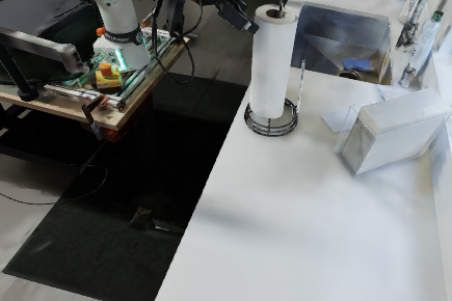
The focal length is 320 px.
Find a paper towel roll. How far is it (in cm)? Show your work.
Pixel: (276, 69)
Opposite edges: (275, 4), (284, 102)
Size in the image = √((284 - 275)² + (102 - 4)²) = 98 px
Actual size ≈ 25.1 cm
Distance from the camera = focal length × actual size / size in the image = 320 × 25.1 / 98 = 82.0 cm
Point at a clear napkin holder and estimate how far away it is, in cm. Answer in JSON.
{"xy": [382, 148], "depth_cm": 79.3}
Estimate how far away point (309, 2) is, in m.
1.513
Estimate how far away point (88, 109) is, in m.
1.040
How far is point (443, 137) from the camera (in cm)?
87.3
